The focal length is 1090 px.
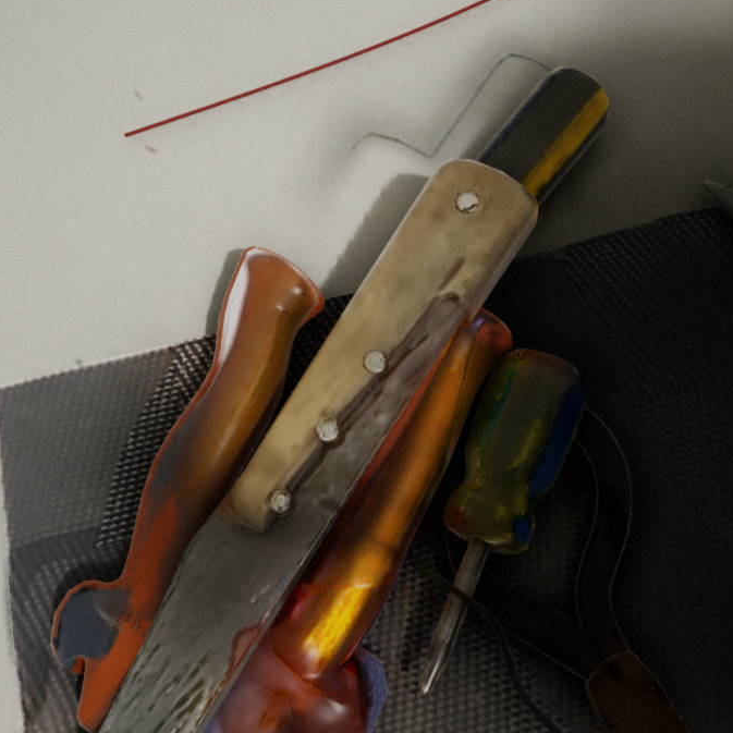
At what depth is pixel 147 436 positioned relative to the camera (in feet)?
0.877

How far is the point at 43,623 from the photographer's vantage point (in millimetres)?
249

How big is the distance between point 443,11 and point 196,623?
0.195 meters

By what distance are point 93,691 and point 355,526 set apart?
6.3 centimetres

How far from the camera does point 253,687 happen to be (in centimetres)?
21.9

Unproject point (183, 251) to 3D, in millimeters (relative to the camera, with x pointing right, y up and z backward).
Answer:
(-49, 31, -292)

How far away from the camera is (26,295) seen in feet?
0.950

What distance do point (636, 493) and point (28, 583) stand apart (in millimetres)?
142

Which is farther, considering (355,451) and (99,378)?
(99,378)

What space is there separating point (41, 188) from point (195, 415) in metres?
0.099

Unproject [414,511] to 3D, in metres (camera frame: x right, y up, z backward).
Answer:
(0.010, -0.031, -0.234)

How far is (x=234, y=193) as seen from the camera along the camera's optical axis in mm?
299

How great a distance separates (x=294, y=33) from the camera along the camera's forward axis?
12.72 inches

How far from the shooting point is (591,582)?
236 millimetres

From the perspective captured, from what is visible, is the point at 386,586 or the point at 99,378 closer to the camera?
the point at 386,586

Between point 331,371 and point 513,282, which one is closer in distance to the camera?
point 331,371

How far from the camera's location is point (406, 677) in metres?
0.237
